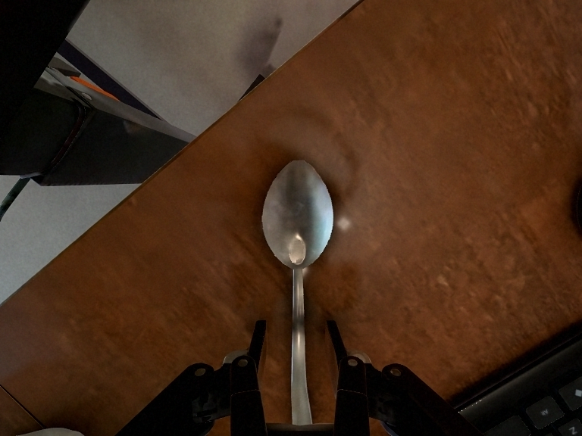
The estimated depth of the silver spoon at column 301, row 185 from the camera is 5.9 inches.
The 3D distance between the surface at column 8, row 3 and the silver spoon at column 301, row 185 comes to 8.5 inches.
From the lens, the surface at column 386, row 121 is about 6.2 inches away.
